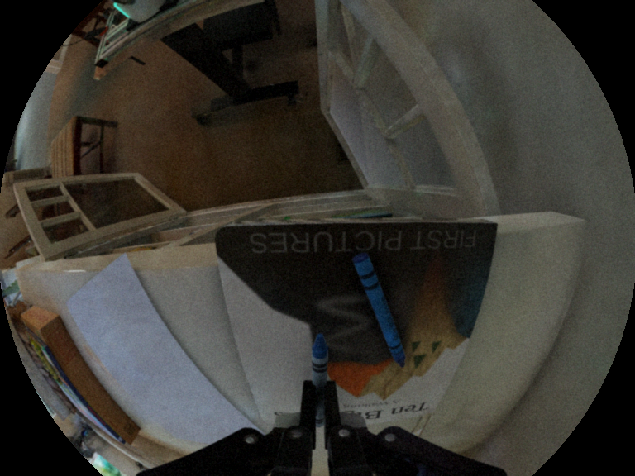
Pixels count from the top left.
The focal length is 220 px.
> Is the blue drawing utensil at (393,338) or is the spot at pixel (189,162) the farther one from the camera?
the spot at pixel (189,162)
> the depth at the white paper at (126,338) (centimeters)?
14.8cm
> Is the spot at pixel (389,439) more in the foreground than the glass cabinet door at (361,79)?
yes
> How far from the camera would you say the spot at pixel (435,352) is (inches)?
4.8in
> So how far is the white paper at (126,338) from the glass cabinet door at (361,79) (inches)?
21.8in
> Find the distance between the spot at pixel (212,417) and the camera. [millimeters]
172mm
